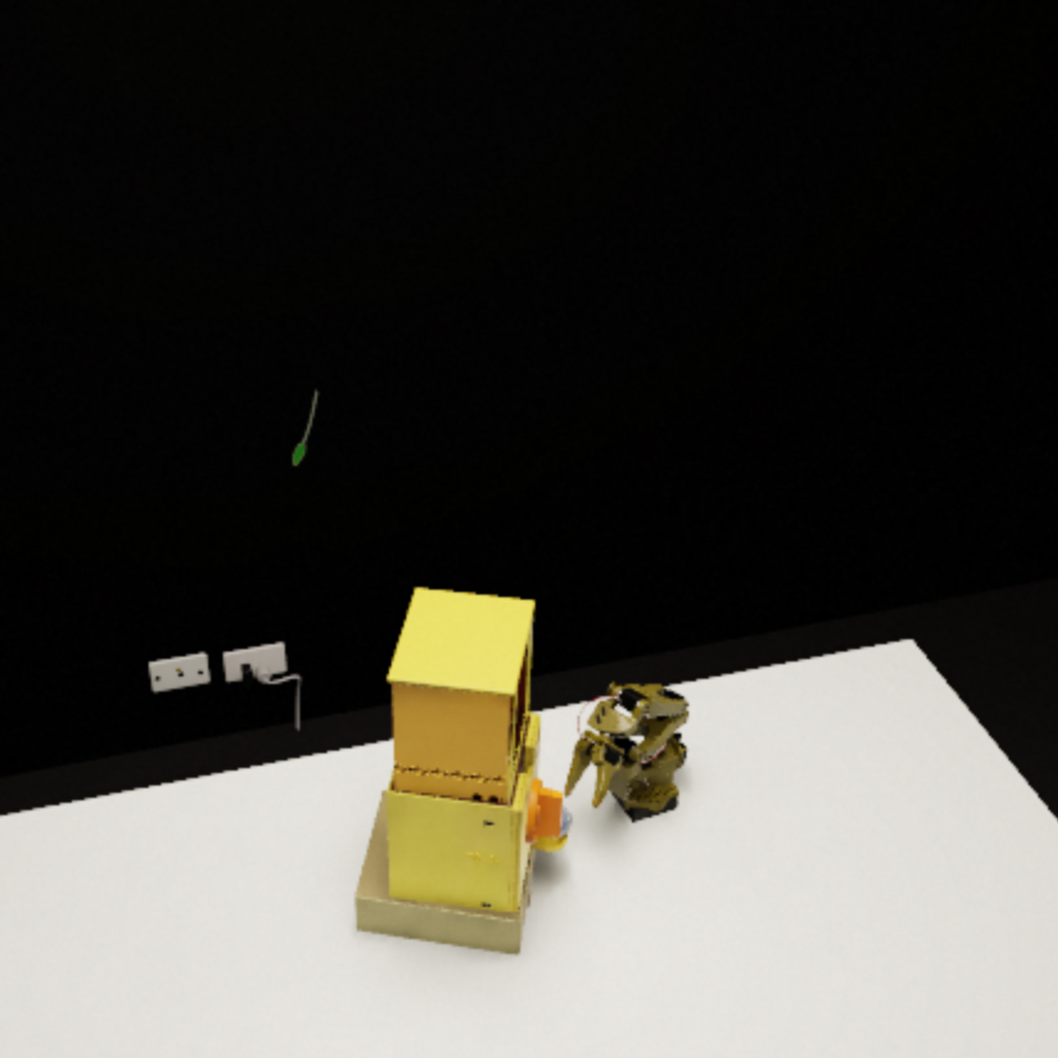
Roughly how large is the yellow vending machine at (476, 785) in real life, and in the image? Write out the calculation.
Physical span ≈ 44.0 cm
Endpoints: (476, 595), (476, 908)
Span in pixels = 908 − 595 = 313 px
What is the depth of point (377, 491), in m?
3.395
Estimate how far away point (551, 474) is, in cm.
350.7
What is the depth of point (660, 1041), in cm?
214.7
